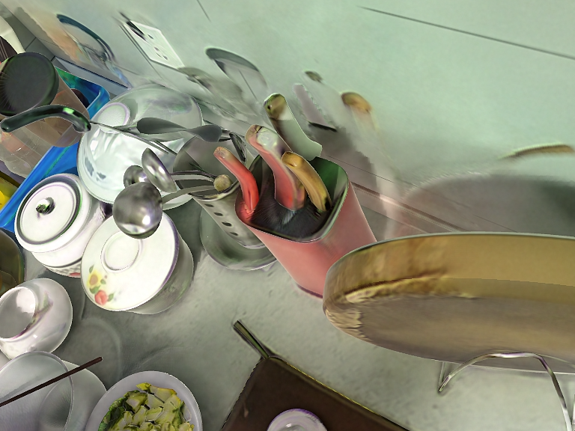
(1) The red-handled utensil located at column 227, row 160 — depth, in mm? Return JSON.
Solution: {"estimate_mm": 559}
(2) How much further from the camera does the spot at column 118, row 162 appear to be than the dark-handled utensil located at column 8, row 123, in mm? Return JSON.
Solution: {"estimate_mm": 206}
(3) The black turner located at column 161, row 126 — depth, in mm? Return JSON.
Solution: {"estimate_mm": 567}
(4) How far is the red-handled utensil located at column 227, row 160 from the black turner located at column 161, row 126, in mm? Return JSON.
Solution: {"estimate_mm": 80}
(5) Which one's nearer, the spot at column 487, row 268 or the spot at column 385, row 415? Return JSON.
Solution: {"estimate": "spot at column 487, row 268"}
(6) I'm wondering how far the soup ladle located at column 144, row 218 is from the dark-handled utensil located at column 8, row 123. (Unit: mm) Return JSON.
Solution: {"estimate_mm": 173}
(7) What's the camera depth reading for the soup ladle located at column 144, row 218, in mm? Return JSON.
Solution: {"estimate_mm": 613}
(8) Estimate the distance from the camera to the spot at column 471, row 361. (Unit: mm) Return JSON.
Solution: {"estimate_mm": 576}
